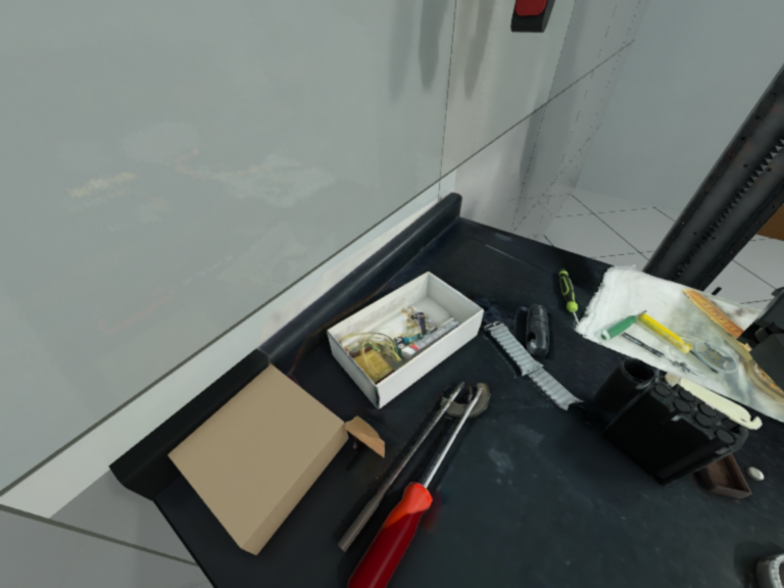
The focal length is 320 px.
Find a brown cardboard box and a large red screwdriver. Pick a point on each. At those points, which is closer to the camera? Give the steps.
Brown cardboard box: pixel (244, 448), depth ≈ 28.5 cm
Large red screwdriver: pixel (381, 573), depth ≈ 23.4 cm
Depths: 23.4 < 28.5
Answer: large red screwdriver
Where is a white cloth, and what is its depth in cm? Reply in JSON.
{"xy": [625, 301], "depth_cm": 45.6}
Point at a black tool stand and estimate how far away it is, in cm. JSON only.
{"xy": [639, 435], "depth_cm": 28.9}
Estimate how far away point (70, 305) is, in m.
0.206
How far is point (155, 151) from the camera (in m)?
0.210
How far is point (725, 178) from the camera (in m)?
0.739
